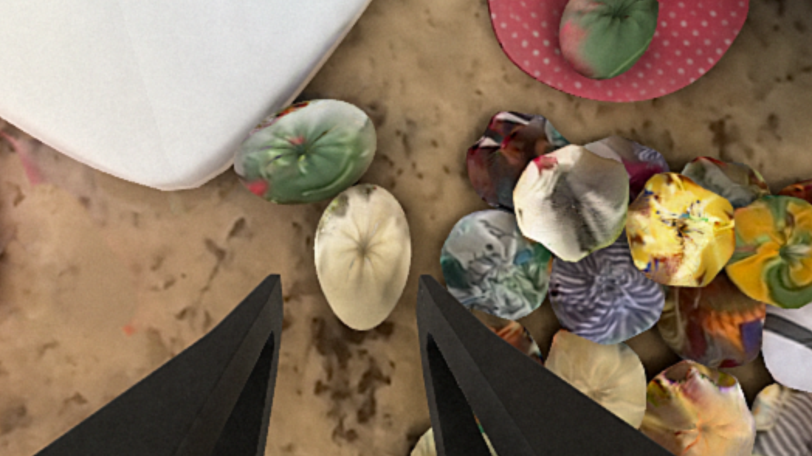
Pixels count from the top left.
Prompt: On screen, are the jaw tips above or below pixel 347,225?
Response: In the picture, the jaw tips are below pixel 347,225.

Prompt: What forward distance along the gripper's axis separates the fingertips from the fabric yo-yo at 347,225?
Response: Ignoring sideways offset, the fabric yo-yo at 347,225 is ahead of the fingertips along the gripper's pointing direction by 0.8 inches.

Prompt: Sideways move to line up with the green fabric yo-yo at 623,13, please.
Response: The left/right displacement of the green fabric yo-yo at 623,13 relative to the tool tip is 3.6 inches right.

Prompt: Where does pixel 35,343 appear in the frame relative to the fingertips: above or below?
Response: Pixel 35,343 appears below the fingertips in the frame.

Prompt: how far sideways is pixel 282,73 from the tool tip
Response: To be in line with pixel 282,73, the fingertips should slide 0.8 inches left.

